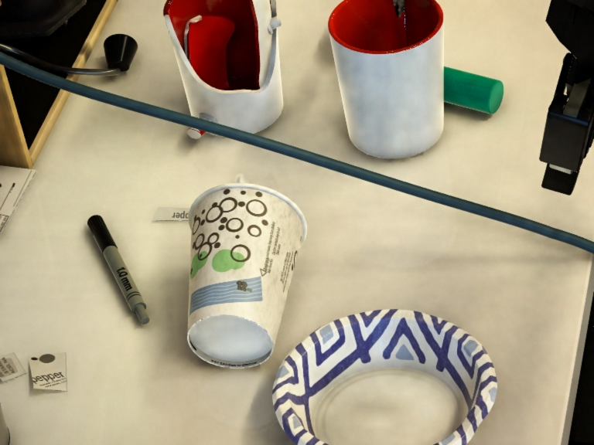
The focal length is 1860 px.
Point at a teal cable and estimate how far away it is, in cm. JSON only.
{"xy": [206, 126], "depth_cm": 134.9}
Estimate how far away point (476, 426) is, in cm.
121.4
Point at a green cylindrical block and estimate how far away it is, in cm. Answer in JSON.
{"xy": [473, 94], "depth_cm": 150.6}
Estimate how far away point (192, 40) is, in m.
1.53
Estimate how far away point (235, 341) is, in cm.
131.2
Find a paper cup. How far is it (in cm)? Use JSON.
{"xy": [244, 282], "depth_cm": 129.9}
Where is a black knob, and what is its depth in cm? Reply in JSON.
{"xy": [114, 48], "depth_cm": 161.2}
